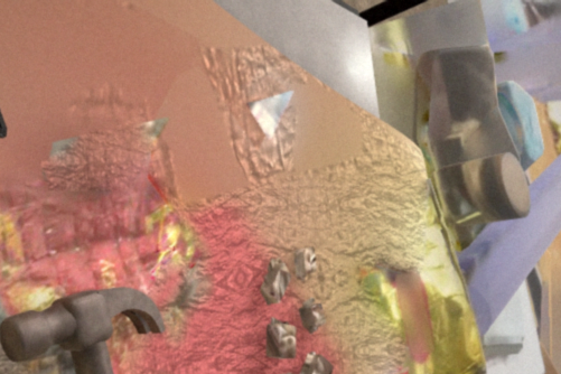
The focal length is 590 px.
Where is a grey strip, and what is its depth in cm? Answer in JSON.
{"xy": [492, 351], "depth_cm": 85.2}
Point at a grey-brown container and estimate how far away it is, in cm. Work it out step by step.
Position in the image: (491, 176)
Edge pixels: (473, 160), (487, 222)
Span in the image = √((487 − 473)² + (222 − 160)²) = 64 px
True span ≈ 8.5 cm
Depth = focal length × true span ÷ span in the image = 590 × 8.5 ÷ 64 = 78.4 cm
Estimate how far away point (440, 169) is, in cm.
81.7
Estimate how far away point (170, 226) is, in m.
0.46
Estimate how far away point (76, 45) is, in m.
0.43
